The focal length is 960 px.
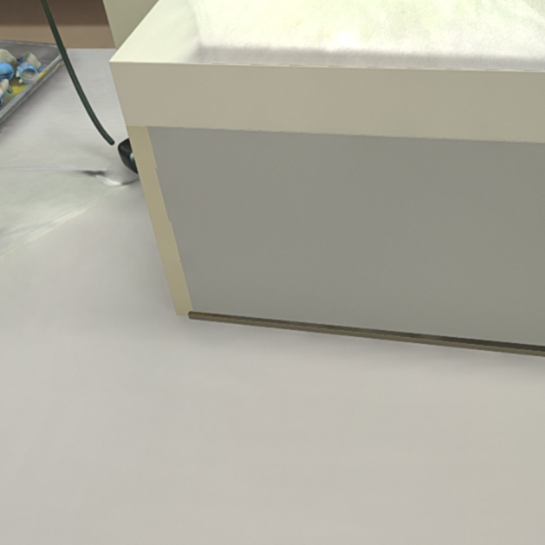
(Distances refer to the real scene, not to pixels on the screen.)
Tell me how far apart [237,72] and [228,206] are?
134mm

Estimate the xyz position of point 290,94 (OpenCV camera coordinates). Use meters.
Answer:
(0.014, -0.137, 0.741)

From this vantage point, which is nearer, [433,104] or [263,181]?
[433,104]

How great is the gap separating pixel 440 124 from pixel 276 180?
14.9cm

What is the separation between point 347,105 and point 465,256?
16.6 cm

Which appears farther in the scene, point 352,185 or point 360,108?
point 352,185

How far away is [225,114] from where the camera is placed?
0.770m

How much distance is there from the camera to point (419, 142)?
0.738 m

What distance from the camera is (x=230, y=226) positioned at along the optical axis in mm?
847

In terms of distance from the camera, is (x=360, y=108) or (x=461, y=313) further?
(x=461, y=313)

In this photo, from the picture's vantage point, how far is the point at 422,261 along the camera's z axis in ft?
2.671

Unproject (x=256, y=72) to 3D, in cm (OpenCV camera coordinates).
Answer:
(-1.3, -15.3, 73.6)

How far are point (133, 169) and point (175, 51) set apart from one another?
1.273 feet

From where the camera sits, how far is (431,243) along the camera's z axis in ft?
2.623

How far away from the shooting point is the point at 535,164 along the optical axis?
723 mm

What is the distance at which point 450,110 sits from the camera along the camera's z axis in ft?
2.338

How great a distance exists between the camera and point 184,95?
76.9cm
